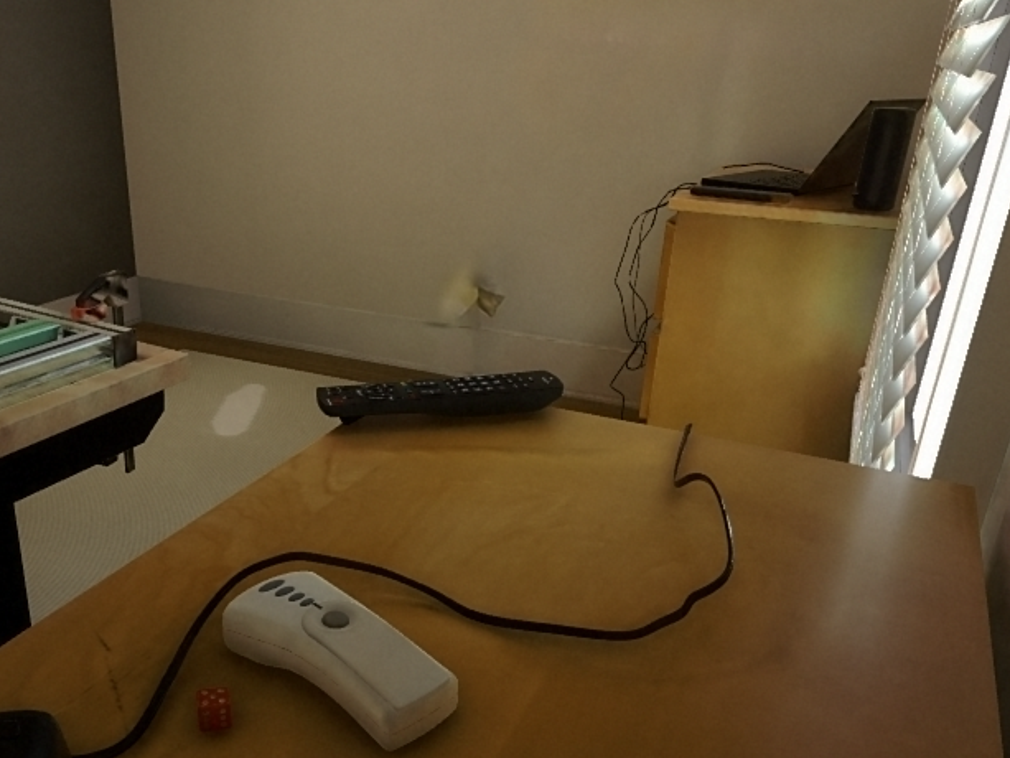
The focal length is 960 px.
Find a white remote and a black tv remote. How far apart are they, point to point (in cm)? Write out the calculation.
White remote: pixel (396, 706), depth ≈ 43.3 cm
Black tv remote: pixel (351, 404), depth ≈ 78.0 cm
Offset across the image ≈ 17.1 cm
Depth offset = 78.0 − 43.3 = 34.7 cm
Total distance = √(offset across the image² + depth offset²) = √(17.1² + 34.7²) = 38.7 cm
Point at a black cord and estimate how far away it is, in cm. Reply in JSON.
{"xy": [444, 598], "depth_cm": 55.0}
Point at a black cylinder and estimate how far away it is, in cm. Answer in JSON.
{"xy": [893, 126], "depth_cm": 175.4}
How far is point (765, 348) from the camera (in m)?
1.935
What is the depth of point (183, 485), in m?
2.426
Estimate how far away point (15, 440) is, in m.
0.942
